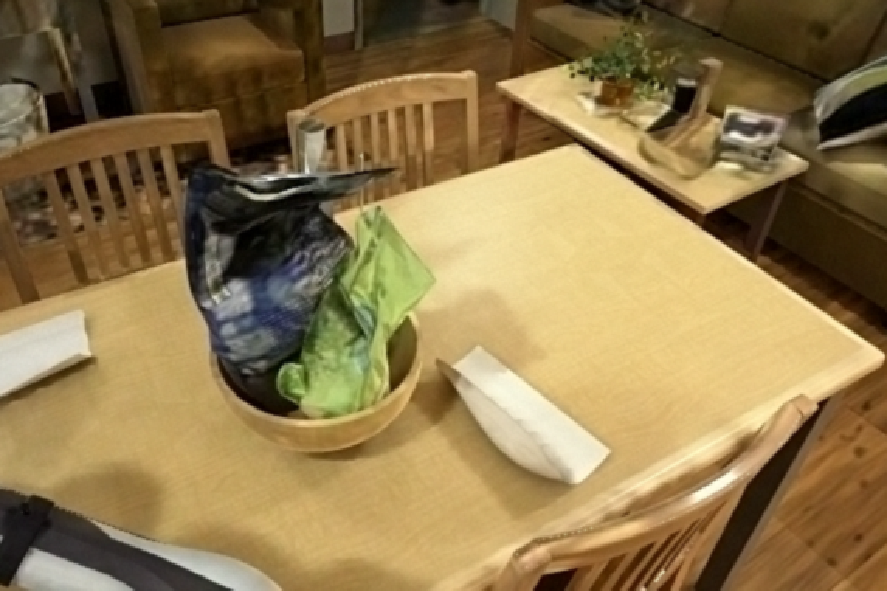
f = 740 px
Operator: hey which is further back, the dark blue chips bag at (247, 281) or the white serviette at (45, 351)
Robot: The white serviette
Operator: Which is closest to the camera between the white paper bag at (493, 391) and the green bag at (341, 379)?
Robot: The green bag
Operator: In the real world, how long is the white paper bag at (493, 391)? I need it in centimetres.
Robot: 24.1 cm
